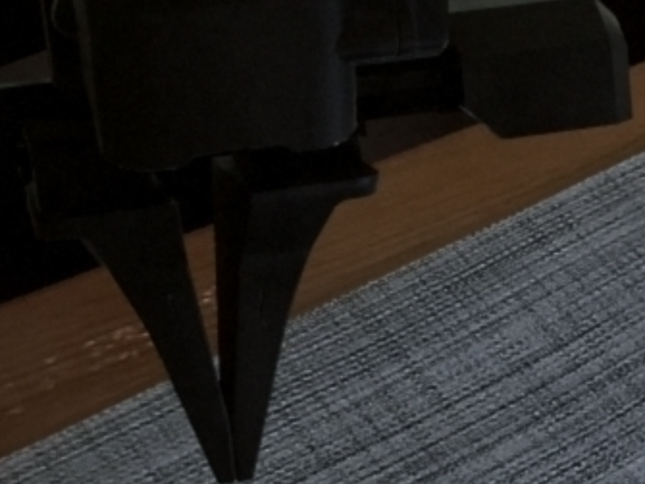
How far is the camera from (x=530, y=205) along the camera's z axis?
79.7 cm

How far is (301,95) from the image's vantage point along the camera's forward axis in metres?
0.34

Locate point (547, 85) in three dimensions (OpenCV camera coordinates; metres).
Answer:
(0.048, -0.033, 0.403)

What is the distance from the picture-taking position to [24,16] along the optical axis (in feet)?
2.65

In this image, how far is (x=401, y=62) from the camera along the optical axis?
0.42 metres

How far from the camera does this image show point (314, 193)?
399 mm

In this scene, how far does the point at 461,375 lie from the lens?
73.4 cm

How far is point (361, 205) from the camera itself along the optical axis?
2.598 ft

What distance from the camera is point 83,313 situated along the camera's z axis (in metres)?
0.75

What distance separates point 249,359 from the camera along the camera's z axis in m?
0.42

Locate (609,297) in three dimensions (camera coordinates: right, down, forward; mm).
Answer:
(116, 23, 764)

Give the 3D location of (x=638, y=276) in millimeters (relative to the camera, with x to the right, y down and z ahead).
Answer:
(129, 14, 771)

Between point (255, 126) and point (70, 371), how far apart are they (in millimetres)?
397

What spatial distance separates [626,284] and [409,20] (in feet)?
1.45
